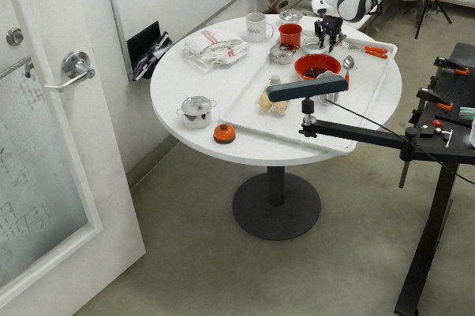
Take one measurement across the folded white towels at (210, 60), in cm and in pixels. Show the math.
Actual span ≈ 22.2 cm
Opposite edges: (190, 65), (247, 52)
Span in the image = √((247 − 190)² + (65 − 52)²) = 58 px
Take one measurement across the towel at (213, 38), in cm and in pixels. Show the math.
Actual span ≈ 20.2 cm
Opposite edges: (184, 47), (235, 33)
Span in the image = √((235 − 184)² + (47 − 33)²) = 53 px
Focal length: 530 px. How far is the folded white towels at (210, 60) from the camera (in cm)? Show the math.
Distance from the camera = focal length × actual span / span in the image = 530 × 22.2 / 58 = 202.9 cm
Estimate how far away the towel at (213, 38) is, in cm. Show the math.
Distance from the camera = focal length × actual span / span in the image = 530 × 20.2 / 53 = 202.0 cm
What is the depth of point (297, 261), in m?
2.14
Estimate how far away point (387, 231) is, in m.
2.24
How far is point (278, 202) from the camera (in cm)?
232.1
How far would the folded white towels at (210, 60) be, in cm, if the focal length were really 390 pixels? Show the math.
Distance from the camera = focal length × actual span / span in the image = 390 × 22.2 / 58 = 149.3 cm
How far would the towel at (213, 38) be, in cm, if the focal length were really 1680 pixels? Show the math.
Distance from the camera = focal length × actual span / span in the image = 1680 × 20.2 / 53 = 640.3 cm
